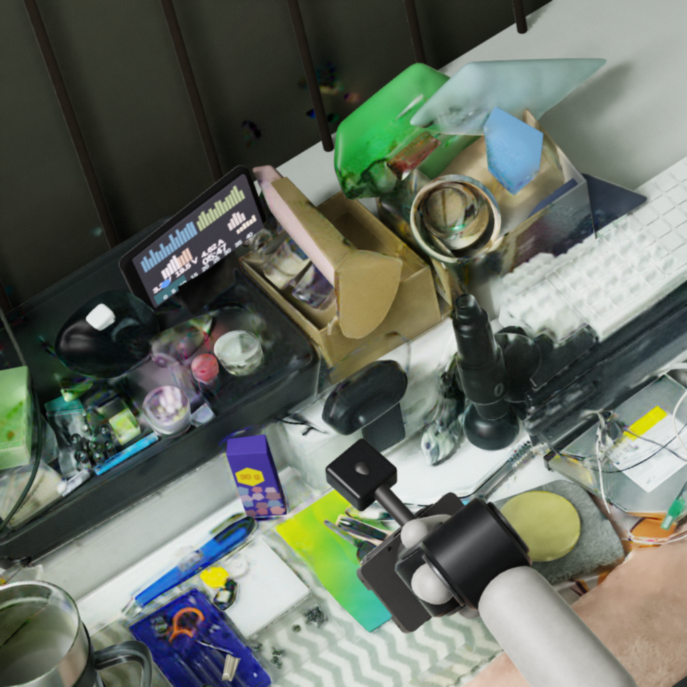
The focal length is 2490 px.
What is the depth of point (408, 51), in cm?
242.0
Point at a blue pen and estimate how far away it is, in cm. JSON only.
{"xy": [99, 467], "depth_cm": 211.0}
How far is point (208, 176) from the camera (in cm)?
235.8
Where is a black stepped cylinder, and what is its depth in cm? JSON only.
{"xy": [492, 363], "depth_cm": 212.5}
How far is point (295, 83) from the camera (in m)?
2.356
